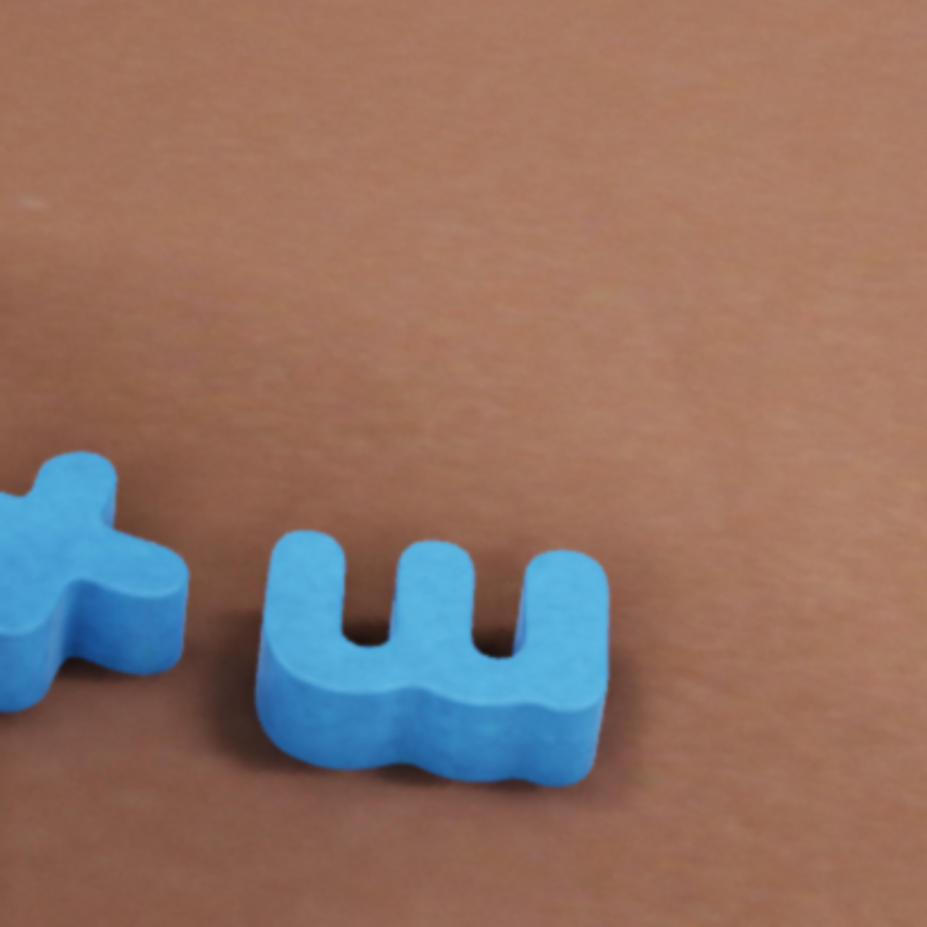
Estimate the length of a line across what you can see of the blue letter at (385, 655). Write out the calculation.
Actual size ≈ 3.5 cm
Endpoints: (261, 646), (606, 673)
Size in the image = √((606 − 261)² + (673 − 646)²) = 346 px
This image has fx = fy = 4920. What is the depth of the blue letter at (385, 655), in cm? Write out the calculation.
Distance from the camera = focal length × actual size / size in the image = 4920 × 3.5 / 346 = 49.8 cm
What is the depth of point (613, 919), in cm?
49.4
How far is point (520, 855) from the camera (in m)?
0.499
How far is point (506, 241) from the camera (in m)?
0.569
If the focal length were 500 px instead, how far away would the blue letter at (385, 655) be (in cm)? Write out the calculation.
Distance from the camera = focal length × actual size / size in the image = 500 × 3.5 / 346 = 5.1 cm
